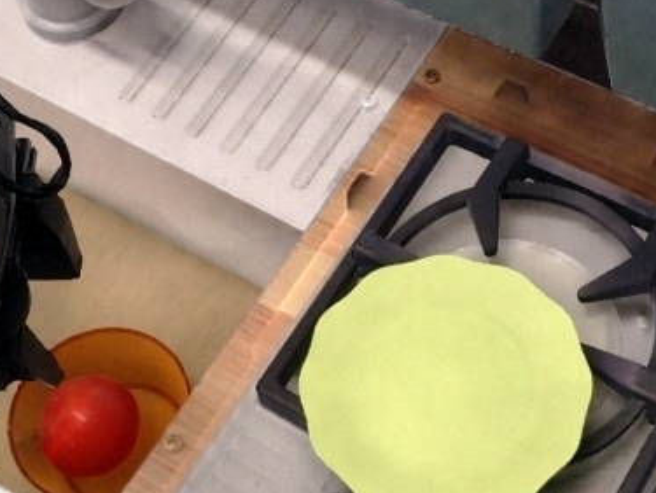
**How far away from the viewer does the red tomato at (100, 420) sit? Report lengths in millimetres.**
about 552 millimeters

**The yellow green plate at (425, 368) — depth? Report lengths in millimetres.**
about 453 millimeters

**How far from the camera would you say the surface at (282, 392) is? Report lengths in millimetres.**
about 473 millimeters

